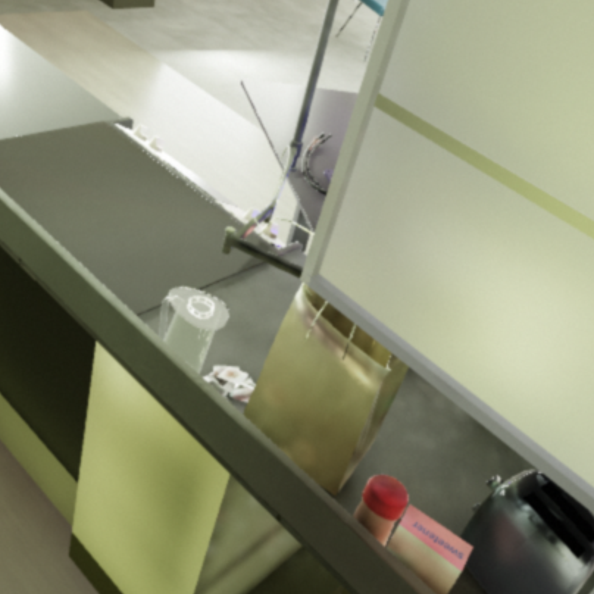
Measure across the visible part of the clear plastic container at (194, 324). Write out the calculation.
Physical span ≈ 12.1 cm
Edge pixels: (161, 311), (212, 338)
Span in pixels = √((212 − 161)² + (338 − 311)²) = 58 px
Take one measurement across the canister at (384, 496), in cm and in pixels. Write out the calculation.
Physical span ≈ 9.8 cm
Edge pixels: (368, 530), (395, 477)
Span in pixels = √((395 − 368)² + (530 − 477)²) = 59 px
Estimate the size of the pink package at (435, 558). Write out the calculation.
Physical span ≈ 11.6 cm
Edge pixels: (395, 531), (459, 574)
Span in pixels = √((459 − 395)² + (574 − 531)²) = 77 px
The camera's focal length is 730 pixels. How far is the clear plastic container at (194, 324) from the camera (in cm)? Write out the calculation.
Distance = focal length × physical span / span in pixels = 730 × 12.1 / 58 = 152.3 cm
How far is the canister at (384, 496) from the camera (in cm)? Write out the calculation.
Distance = focal length × physical span / span in pixels = 730 × 9.8 / 59 = 121.3 cm
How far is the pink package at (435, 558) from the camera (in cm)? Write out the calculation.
Distance = focal length × physical span / span in pixels = 730 × 11.6 / 77 = 110.0 cm
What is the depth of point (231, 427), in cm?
134.9
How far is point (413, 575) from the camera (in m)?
1.18
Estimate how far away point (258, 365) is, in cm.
161.5
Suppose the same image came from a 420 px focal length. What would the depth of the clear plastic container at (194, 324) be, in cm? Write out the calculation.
Distance = focal length × physical span / span in pixels = 420 × 12.1 / 58 = 87.6 cm
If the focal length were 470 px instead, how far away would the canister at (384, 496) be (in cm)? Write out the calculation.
Distance = focal length × physical span / span in pixels = 470 × 9.8 / 59 = 78.1 cm
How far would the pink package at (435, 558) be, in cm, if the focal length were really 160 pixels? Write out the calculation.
Distance = focal length × physical span / span in pixels = 160 × 11.6 / 77 = 24.1 cm
